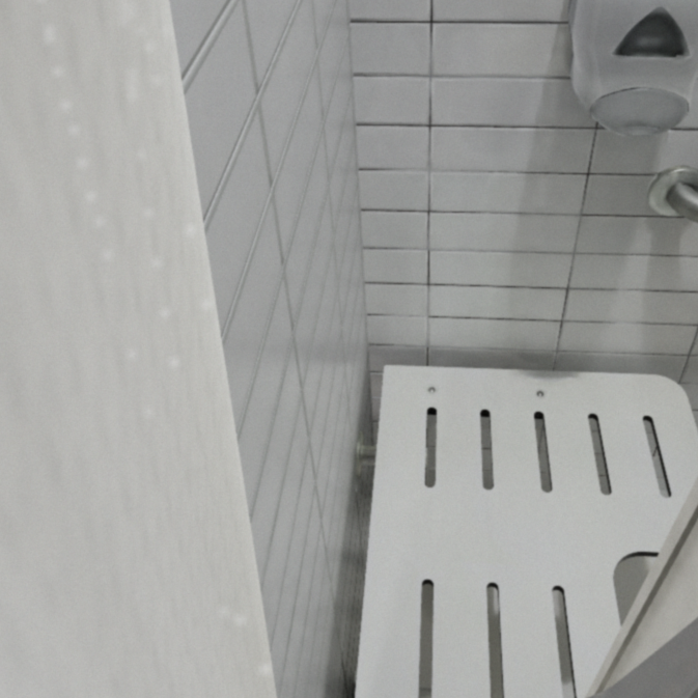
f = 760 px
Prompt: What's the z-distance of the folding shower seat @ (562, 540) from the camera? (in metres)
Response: 1.101

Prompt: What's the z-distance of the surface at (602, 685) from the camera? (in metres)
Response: 0.101

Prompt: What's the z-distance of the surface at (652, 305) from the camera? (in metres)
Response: 1.228

